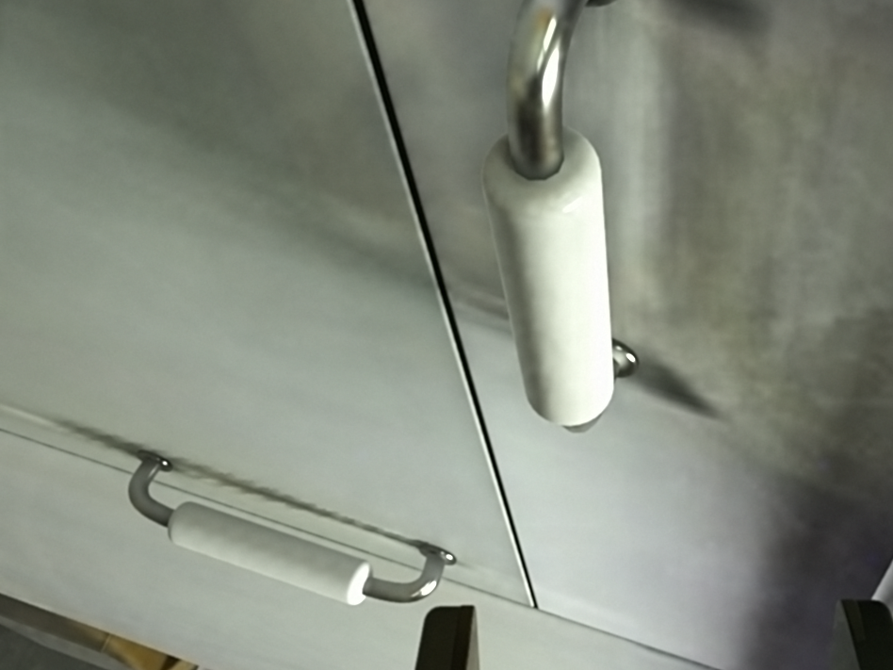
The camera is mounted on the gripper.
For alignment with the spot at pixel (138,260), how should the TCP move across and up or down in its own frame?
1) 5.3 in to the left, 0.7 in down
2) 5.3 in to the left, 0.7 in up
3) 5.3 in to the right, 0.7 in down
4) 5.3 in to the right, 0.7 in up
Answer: 1
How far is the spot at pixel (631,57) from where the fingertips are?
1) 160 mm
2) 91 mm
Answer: 2
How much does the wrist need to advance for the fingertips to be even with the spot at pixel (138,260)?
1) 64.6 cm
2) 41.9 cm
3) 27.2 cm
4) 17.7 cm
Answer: 4
